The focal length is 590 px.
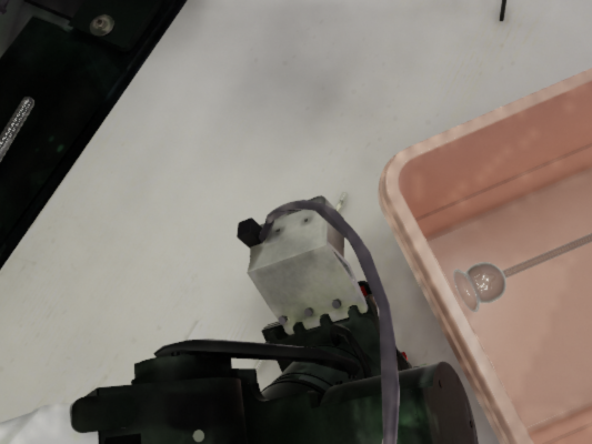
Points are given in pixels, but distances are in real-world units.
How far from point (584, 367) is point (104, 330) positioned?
0.381 m

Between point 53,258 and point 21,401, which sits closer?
point 21,401

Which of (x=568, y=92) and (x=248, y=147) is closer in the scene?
(x=568, y=92)

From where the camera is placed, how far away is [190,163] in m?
0.536

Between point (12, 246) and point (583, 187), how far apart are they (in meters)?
0.498

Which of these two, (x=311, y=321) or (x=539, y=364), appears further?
(x=539, y=364)

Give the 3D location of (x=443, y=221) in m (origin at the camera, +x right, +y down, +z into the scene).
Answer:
(0.119, 0.000, 0.475)

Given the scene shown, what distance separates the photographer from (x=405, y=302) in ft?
1.561

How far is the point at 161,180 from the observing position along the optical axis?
20.99 inches

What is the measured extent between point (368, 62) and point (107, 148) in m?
0.259

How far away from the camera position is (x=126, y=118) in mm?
559

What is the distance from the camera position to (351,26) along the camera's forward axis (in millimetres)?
569

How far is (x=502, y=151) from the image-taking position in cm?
40.4

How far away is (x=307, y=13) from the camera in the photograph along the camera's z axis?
57.9cm

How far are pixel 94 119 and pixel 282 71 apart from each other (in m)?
0.186

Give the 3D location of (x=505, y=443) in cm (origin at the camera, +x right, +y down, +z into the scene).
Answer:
(11.0, 11.6, 31.0)

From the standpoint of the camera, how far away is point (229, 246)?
50.6 cm
